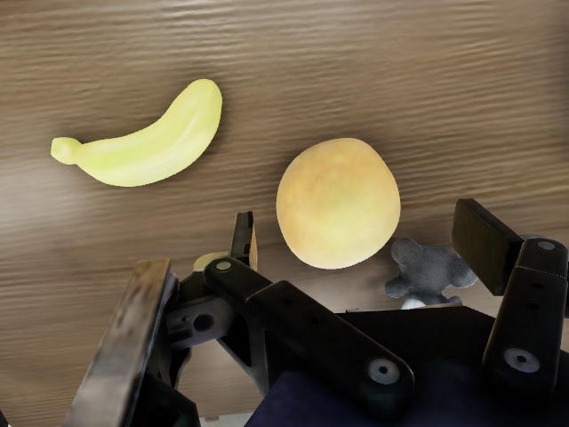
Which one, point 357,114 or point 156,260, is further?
point 357,114

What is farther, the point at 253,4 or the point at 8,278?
the point at 8,278

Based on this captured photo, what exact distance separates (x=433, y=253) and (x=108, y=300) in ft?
0.71

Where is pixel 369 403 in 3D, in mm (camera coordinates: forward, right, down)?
(67, 15, 33)

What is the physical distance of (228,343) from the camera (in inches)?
4.49

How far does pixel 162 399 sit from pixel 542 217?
0.26 metres

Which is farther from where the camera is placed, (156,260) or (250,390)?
(250,390)

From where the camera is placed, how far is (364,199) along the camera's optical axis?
0.563 ft

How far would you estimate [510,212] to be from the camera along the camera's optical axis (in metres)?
0.24

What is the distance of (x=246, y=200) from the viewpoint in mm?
235

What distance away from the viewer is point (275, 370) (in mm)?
98

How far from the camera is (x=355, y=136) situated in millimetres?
221

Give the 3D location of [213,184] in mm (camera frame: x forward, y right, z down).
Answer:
(230, -43, -18)

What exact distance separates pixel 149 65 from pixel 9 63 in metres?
0.07

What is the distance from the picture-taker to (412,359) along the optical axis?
81mm

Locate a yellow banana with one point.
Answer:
(201, 115)

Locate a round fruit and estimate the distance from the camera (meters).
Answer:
(356, 205), 0.171 meters

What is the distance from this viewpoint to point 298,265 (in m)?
0.26

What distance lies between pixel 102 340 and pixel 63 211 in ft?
0.60
